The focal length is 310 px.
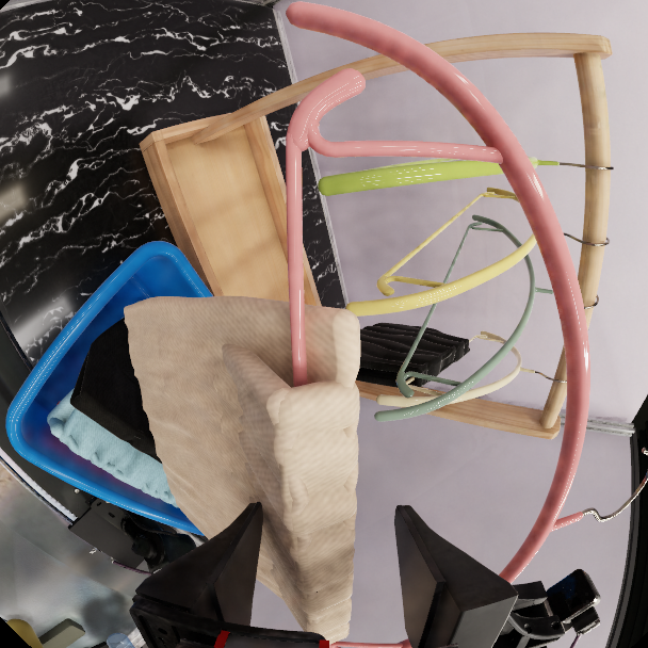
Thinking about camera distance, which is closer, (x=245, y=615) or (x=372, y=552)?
(x=245, y=615)

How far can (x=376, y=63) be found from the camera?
0.231m

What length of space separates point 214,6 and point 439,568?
817 millimetres

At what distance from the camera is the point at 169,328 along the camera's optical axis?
175 mm

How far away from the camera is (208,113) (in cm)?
44.0

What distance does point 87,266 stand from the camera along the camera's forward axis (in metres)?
0.343

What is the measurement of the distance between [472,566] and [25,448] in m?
0.387

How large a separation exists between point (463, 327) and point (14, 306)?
3.077 ft

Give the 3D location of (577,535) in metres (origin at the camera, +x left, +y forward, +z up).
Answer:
(-0.591, 0.432, -0.510)

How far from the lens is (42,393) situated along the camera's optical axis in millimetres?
297

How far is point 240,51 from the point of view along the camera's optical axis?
17.50 inches

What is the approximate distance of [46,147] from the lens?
246 mm

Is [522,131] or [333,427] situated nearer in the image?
[333,427]

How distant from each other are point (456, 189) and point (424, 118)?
170mm

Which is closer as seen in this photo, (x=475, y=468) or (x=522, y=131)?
(x=522, y=131)

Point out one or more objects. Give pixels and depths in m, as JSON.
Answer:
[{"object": "beige garment", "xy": [245, 451], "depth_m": 0.134}, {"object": "lime green hanger", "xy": [372, 182], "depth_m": 0.150}, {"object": "cream hanger", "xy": [478, 392], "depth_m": 0.316}, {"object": "yellow hanger", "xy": [424, 300], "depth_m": 0.213}, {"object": "pale green hanger", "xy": [517, 331], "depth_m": 0.265}, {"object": "pink hanger", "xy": [467, 94], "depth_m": 0.061}]

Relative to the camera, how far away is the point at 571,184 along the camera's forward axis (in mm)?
428

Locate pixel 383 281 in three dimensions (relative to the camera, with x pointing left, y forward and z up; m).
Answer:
(-0.048, 0.247, 0.034)
